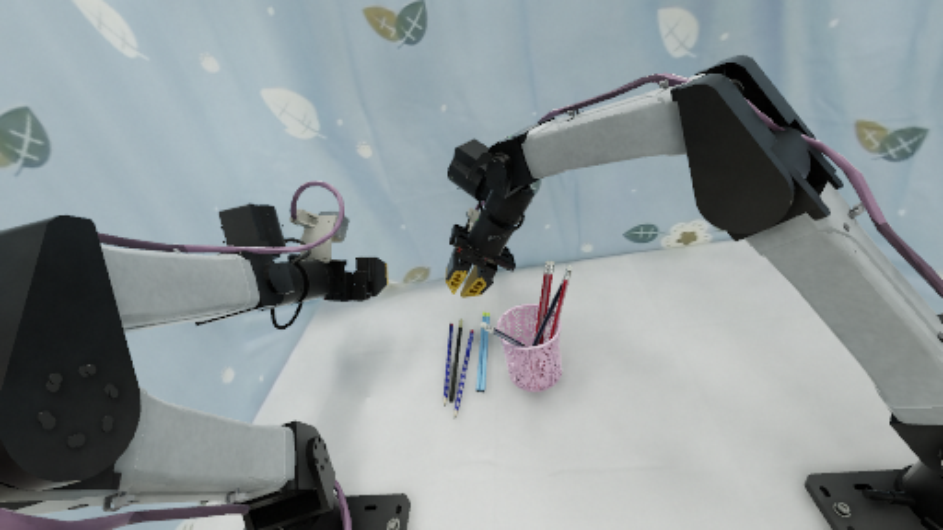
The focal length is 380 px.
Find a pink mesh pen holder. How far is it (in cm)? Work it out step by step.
Location: (544, 383)
Endpoints: (529, 304), (529, 391)
Apparent span = 391 - 304 = 87 px
Actual span: about 12.4 cm
Depth = focal length * actual span / apparent span = 380 * 12.4 / 87 = 54.2 cm
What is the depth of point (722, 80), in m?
0.28
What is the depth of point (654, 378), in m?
0.53
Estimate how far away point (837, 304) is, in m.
0.30
